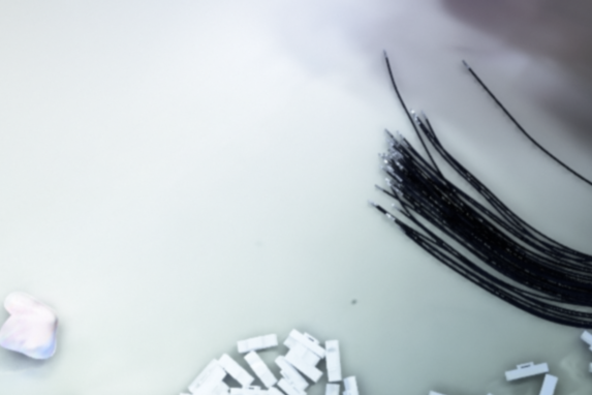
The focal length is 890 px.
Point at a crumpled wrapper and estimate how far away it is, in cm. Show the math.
Location: (39, 325)
Endpoints: (24, 353), (34, 297)
Apparent size = √((34 - 24)² + (353 - 297)²) = 57 px
Actual size ≈ 4.5 cm
Depth = focal length × actual size / apparent size = 890 × 4.5 / 57 = 70.3 cm
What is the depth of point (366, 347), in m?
0.622
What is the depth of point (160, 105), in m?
0.700
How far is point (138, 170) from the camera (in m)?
0.692
